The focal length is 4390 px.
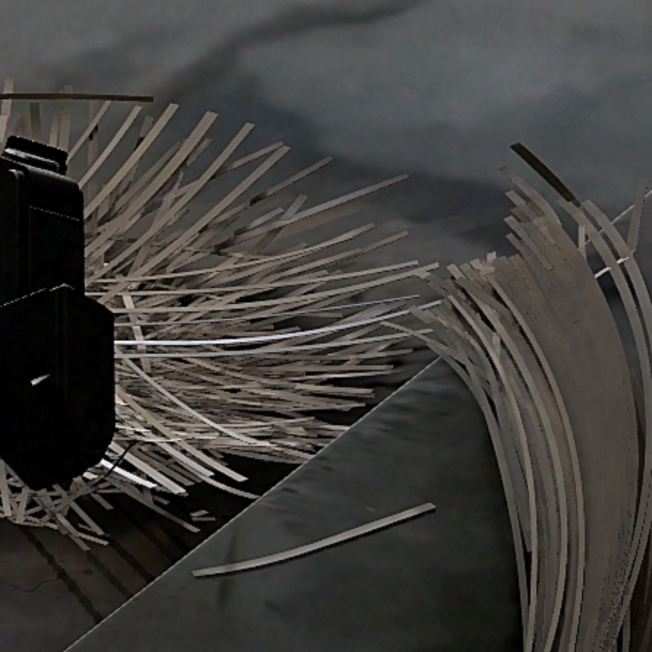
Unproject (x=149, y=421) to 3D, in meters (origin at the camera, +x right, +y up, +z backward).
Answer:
(-0.196, -0.107, -4.898)

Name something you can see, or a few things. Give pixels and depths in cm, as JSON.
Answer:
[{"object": "bamboo strip", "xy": [521, 433], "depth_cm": 437.2}]

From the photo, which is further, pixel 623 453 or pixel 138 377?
pixel 138 377

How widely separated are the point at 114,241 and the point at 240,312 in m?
0.176

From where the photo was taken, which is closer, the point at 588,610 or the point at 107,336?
the point at 588,610

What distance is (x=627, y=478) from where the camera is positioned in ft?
13.861

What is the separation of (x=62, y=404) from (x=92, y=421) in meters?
0.041

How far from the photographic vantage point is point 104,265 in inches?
212.07

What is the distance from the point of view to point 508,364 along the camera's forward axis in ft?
14.872

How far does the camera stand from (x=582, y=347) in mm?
4471

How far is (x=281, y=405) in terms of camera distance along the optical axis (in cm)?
503.4

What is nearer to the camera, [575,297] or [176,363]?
[575,297]

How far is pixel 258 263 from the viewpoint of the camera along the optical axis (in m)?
5.166

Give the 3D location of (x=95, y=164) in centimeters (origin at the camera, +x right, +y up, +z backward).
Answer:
(-28.2, 19.8, -538.7)

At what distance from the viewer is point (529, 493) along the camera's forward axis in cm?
427.3

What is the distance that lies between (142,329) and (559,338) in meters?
0.883

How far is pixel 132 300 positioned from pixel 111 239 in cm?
10.1

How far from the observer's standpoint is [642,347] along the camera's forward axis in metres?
4.440
